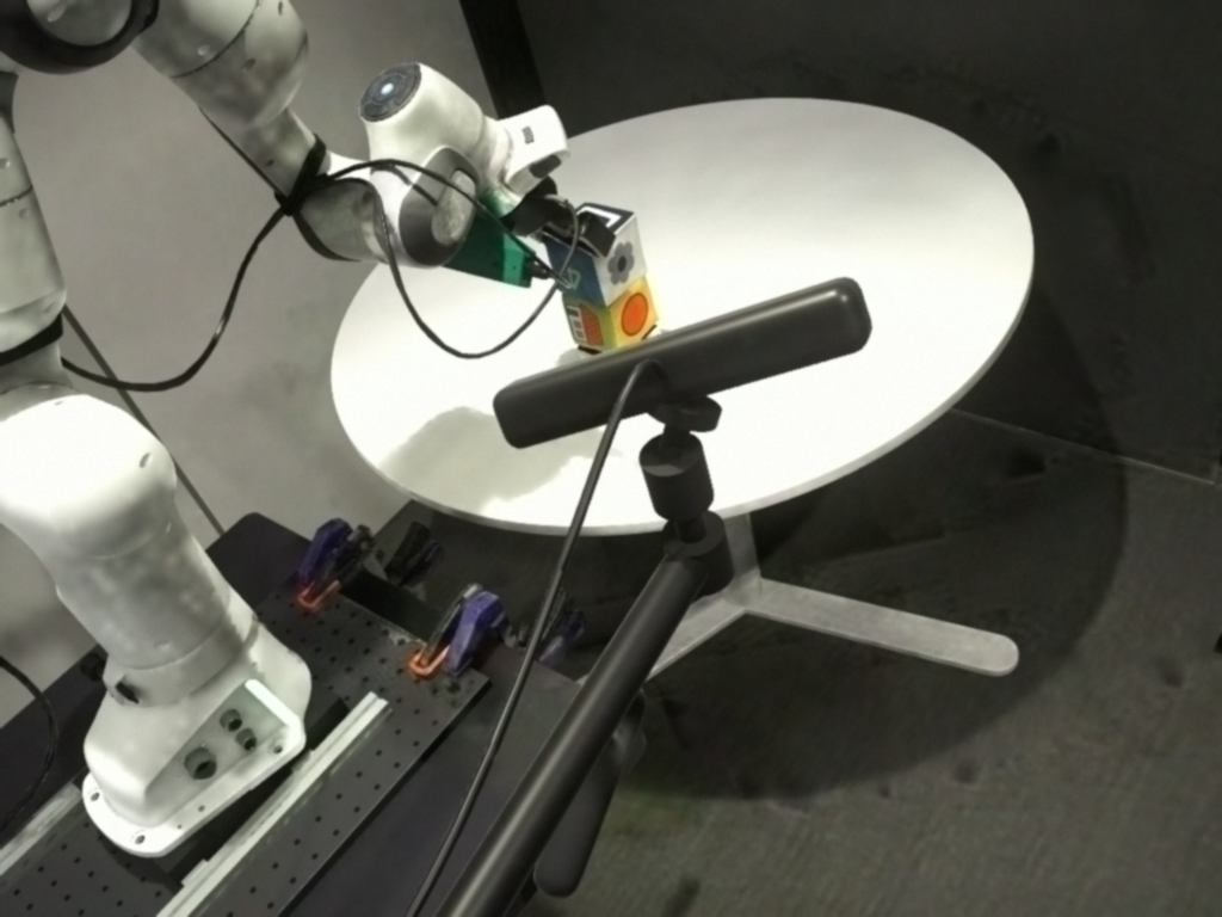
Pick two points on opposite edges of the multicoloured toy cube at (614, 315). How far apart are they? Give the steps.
True size ≈ 10.6 cm
Edge pixels: (569, 325), (655, 307)
Size in pixels = √((655 - 569)² + (325 - 307)²) = 88 px
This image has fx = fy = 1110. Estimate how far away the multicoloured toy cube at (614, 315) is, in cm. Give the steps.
Depth = focal length · true size / size in pixels = 1110 · 10.6 / 88 = 133.7 cm
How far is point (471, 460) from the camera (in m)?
1.38
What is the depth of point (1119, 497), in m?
2.02
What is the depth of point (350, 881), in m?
0.94
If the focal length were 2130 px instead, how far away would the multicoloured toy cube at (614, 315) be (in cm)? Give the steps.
Depth = focal length · true size / size in pixels = 2130 · 10.6 / 88 = 256.6 cm
